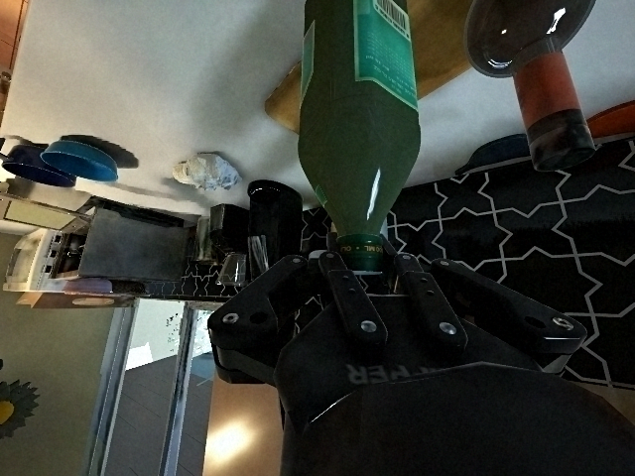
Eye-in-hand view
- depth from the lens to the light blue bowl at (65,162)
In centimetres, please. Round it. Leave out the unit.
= 50
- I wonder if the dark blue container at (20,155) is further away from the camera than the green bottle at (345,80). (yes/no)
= yes
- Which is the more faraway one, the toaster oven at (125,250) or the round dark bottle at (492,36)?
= toaster oven
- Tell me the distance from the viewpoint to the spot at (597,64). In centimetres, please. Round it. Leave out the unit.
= 29
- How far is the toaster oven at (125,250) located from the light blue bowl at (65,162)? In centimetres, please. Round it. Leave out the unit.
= 37
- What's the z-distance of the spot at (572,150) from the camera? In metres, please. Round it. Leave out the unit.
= 0.16
